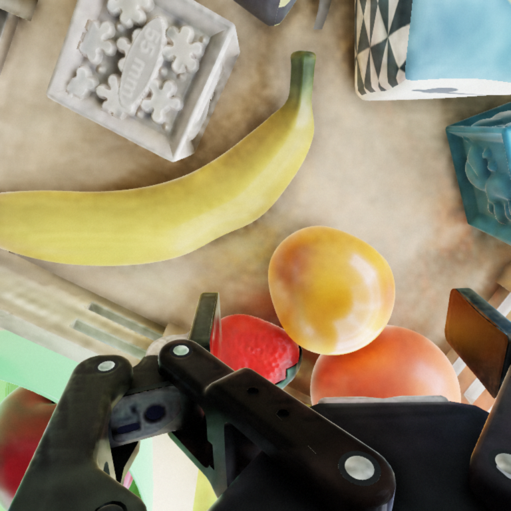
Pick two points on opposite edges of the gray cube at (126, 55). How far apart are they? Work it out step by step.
Real size ≈ 7.2 cm
Edge pixels: (67, 29), (219, 97)
Size in pixels = √((219 − 67)² + (97 − 29)²) = 167 px
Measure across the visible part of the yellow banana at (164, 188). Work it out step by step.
Real size ≈ 14.8 cm
Edge pixels: (26, 256), (313, 117)
Size in pixels = √((313 − 26)² + (256 − 117)²) = 319 px
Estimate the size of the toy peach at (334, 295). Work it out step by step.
Real size ≈ 5.9 cm
Edge pixels: (311, 226), (353, 351)
Size in pixels = √((353 − 311)² + (351 − 226)²) = 132 px
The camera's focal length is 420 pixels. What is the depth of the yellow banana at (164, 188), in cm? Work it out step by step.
Distance = focal length × real size / size in pixels = 420 × 14.8 / 319 = 19.5 cm
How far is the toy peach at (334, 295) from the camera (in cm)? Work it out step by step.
Distance = focal length × real size / size in pixels = 420 × 5.9 / 132 = 18.8 cm
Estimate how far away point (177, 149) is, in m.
0.164
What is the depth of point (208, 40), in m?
0.155
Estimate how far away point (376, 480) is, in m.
0.069
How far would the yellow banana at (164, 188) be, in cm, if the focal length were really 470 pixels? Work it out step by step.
Distance = focal length × real size / size in pixels = 470 × 14.8 / 319 = 21.8 cm
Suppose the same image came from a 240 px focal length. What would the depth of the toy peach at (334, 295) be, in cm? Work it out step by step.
Distance = focal length × real size / size in pixels = 240 × 5.9 / 132 = 10.7 cm
